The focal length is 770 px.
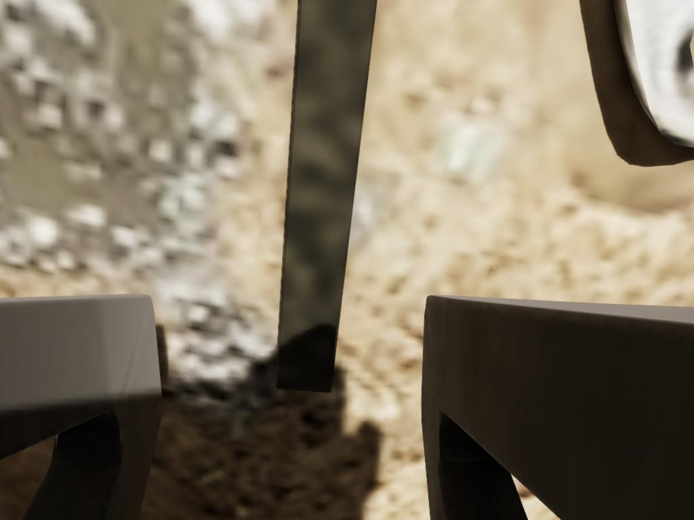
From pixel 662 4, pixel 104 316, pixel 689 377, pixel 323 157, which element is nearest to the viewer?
pixel 689 377

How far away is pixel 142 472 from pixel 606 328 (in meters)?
0.058

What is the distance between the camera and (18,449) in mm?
50

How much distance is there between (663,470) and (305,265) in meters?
0.109

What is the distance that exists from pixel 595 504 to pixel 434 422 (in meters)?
0.042

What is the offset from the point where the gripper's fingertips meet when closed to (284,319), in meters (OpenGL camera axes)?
(-0.005, -0.001, -0.057)

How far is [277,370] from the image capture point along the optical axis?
0.147 meters

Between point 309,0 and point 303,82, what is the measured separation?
1.2cm

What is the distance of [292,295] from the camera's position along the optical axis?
5.36 inches

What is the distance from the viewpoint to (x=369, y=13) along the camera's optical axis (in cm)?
10.8

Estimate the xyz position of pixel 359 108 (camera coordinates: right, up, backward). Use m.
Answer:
(0.002, 0.023, -0.116)

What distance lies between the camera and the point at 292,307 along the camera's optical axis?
5.42 inches

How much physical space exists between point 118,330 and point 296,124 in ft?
0.190

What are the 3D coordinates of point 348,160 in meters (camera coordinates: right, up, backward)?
(0.000, 0.016, -0.121)

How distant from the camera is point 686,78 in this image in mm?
105

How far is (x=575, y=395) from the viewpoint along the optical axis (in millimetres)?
33

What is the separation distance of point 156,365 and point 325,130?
0.051m

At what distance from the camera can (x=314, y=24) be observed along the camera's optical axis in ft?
0.357

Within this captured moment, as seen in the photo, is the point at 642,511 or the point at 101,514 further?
the point at 101,514

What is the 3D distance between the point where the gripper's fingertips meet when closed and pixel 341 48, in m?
0.050

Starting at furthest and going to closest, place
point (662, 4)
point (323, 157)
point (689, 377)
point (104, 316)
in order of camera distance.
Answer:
point (323, 157) → point (662, 4) → point (104, 316) → point (689, 377)

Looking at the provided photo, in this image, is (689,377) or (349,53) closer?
(689,377)

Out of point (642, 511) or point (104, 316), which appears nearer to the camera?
point (642, 511)

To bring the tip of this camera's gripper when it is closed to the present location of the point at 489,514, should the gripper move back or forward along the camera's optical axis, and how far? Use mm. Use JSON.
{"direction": "back", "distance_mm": 18}

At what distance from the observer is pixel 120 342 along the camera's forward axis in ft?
0.225

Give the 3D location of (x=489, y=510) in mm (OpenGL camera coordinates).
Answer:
(12, -21, -64)
